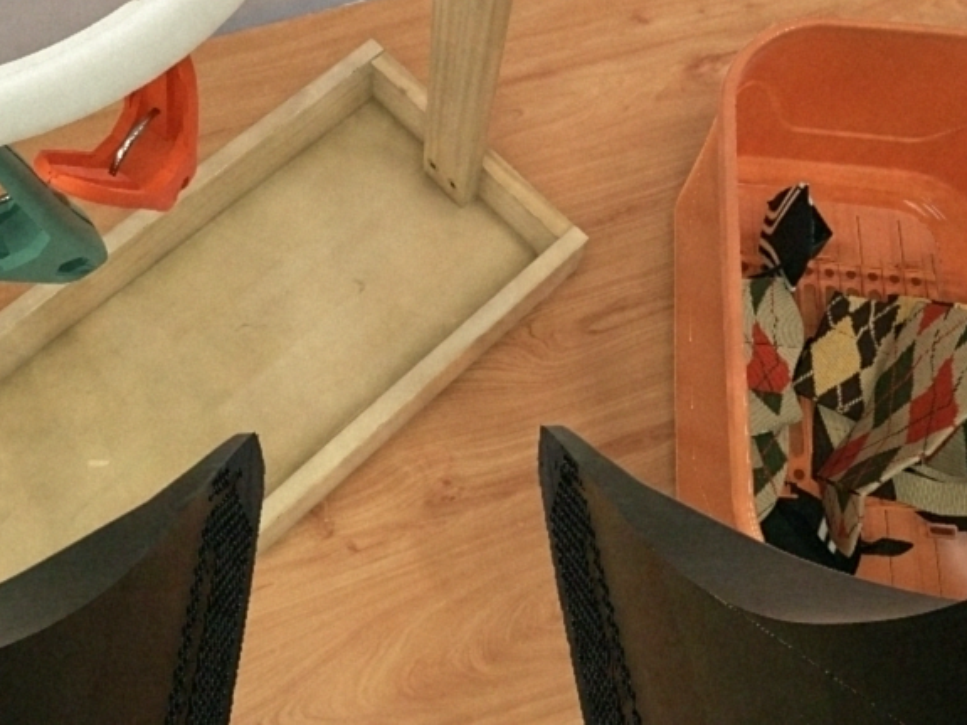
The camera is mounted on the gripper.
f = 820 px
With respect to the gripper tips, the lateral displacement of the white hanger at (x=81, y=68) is 4.3 cm left.
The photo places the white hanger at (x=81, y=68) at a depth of 11.9 cm.
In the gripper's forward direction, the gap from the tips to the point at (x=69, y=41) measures 3.7 cm.
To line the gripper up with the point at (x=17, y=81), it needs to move 5.2 cm left.
